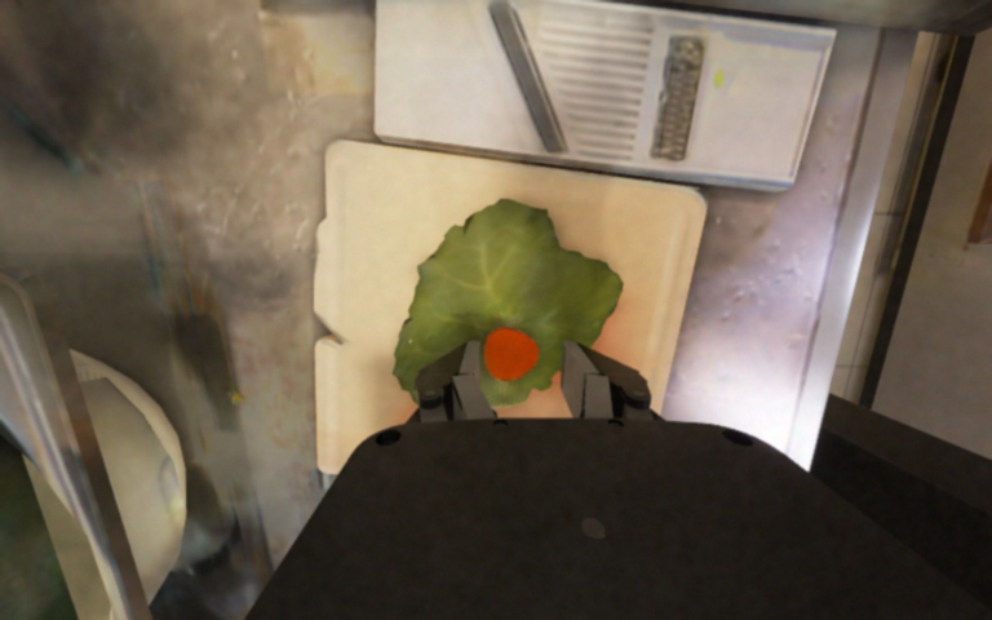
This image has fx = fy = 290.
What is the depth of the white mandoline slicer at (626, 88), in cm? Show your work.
Physical size ≈ 22.0 cm
Edges: (374, 59), (813, 111)
Size in the image = √((813 - 374)² + (111 - 59)²) = 442 px
Distance = focal length · physical size / size in the image = 290 · 22.0 / 442 = 14.4 cm
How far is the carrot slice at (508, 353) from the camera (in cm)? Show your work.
Physical size ≈ 3.1 cm
Edges: (484, 353), (538, 353)
Size in the image = 538 - 484 = 54 px
Distance = focal length · physical size / size in the image = 290 · 3.1 / 54 = 16.6 cm
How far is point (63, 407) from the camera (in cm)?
10.2
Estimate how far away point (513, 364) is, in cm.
16.5
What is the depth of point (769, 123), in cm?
14.6
